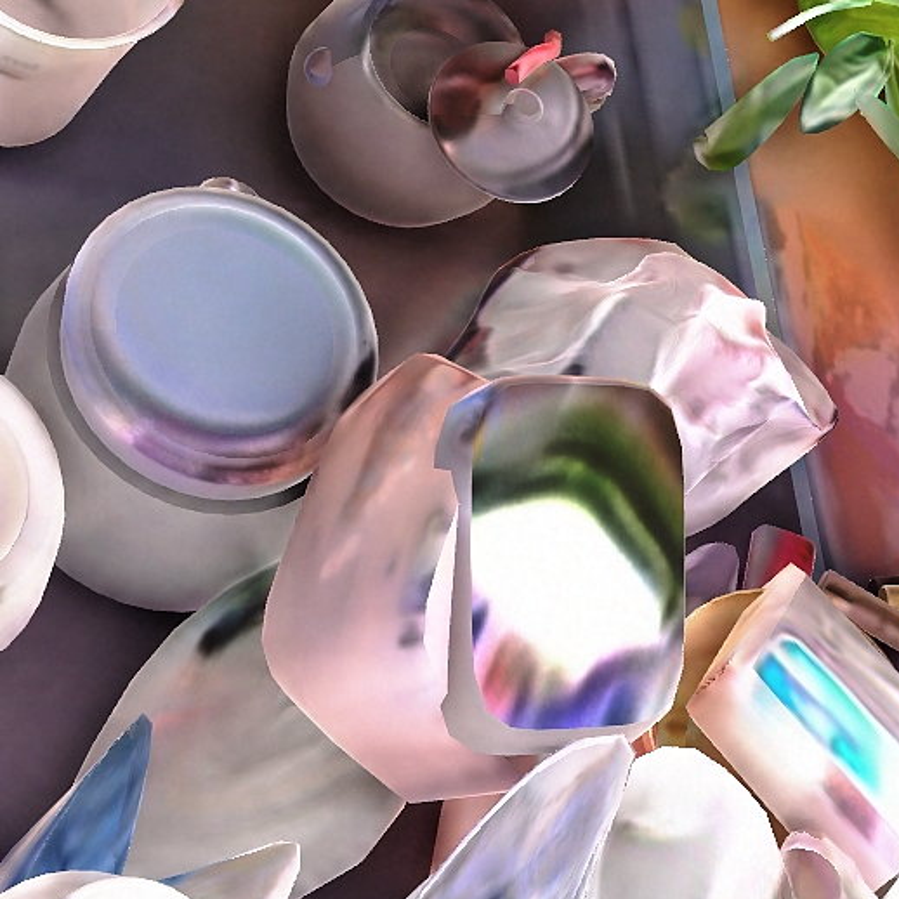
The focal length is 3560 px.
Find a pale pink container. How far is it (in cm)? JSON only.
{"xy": [380, 625], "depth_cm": 98.2}
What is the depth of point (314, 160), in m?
1.146
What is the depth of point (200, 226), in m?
1.037
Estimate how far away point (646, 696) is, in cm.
104.2
